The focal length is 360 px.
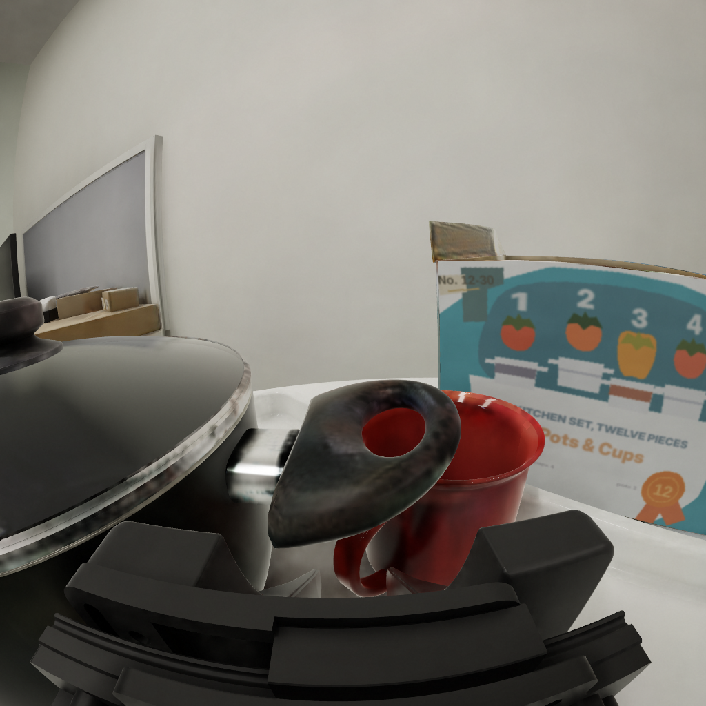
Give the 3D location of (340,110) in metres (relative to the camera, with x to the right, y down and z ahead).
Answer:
(-0.024, -0.491, 0.605)

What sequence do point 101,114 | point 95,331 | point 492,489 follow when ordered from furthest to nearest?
point 101,114
point 95,331
point 492,489

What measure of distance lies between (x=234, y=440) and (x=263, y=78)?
0.875 meters

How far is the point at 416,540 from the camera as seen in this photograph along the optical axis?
134mm

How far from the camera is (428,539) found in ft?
0.430

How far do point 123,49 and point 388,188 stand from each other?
1272 mm

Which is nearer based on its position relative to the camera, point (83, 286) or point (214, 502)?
point (214, 502)

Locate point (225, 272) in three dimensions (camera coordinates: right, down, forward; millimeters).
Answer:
(-314, -197, 820)

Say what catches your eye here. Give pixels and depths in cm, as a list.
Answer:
- small parcel (112, 304): 81.1 cm

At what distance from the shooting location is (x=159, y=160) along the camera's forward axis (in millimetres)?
812

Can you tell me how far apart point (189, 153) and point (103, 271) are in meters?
0.564

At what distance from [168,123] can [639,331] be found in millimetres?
1139

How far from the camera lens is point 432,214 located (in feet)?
1.970

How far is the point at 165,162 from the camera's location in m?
0.816

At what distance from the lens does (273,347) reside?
0.817 m

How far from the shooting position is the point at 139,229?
0.885m

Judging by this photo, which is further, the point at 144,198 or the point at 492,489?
the point at 144,198

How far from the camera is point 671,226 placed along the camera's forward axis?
421mm
